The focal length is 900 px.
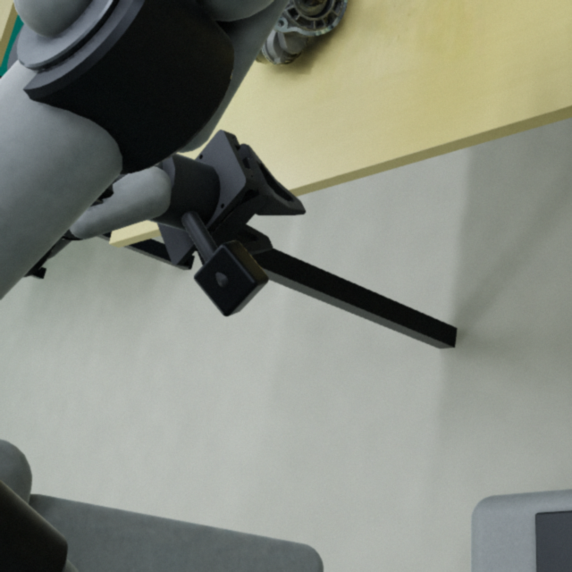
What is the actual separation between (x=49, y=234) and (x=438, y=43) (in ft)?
2.090

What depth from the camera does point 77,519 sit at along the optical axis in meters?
0.619

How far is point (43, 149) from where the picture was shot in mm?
383

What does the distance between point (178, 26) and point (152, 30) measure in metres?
0.015

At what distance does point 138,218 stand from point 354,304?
37.72 inches

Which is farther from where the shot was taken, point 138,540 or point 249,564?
point 249,564

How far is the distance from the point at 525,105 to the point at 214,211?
0.313m

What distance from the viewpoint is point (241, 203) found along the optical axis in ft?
2.317

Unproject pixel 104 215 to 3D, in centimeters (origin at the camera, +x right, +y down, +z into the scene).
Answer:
(-13.2, -5.1, 65.0)

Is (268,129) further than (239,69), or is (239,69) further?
(268,129)

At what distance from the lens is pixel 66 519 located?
614 millimetres

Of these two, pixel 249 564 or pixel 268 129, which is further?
pixel 268 129

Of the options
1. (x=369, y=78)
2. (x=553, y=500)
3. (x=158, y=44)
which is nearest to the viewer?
(x=158, y=44)

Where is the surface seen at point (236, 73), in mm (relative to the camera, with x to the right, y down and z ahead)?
(-24, -103, 434)

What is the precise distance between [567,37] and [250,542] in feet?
1.696

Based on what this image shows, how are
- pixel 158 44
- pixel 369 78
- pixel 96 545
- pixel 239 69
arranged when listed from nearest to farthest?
pixel 158 44 < pixel 239 69 < pixel 96 545 < pixel 369 78

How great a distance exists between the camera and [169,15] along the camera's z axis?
0.377 metres

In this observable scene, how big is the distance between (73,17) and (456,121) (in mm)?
566

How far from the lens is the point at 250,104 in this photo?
1.199 m

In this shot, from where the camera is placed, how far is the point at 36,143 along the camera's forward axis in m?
0.382

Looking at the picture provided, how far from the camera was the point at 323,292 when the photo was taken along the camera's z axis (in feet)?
5.080

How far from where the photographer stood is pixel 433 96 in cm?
91.7

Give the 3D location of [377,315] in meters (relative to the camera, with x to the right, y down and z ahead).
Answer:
(0.167, 0.054, 1.630)
